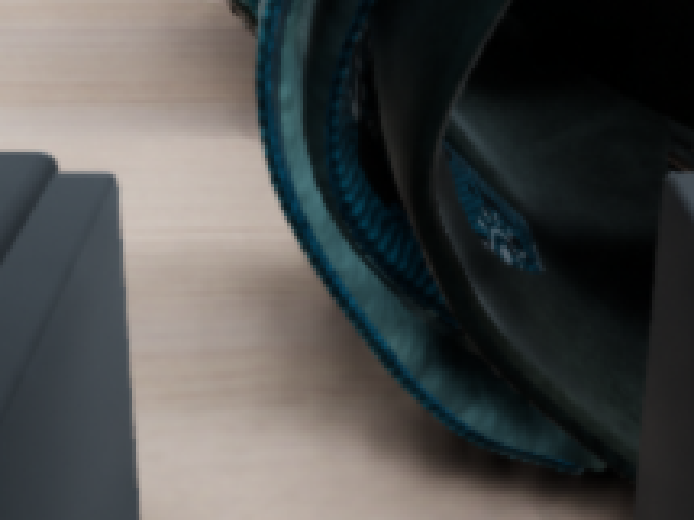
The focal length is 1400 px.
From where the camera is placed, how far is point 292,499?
10.9cm

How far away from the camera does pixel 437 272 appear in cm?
9.4

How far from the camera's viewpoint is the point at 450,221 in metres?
0.105

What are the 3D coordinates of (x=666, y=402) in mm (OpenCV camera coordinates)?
(16, 7, 69)

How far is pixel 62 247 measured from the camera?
61mm

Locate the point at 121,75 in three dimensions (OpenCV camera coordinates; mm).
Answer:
(-25, -21, 156)

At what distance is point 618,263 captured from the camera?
0.435ft

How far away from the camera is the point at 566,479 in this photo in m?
0.115

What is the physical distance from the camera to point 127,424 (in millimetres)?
74

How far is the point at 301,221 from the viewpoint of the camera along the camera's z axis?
0.093 meters

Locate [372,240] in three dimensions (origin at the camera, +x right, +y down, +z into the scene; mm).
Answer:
(2, -1, 98)

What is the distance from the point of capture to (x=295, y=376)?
12.0 cm
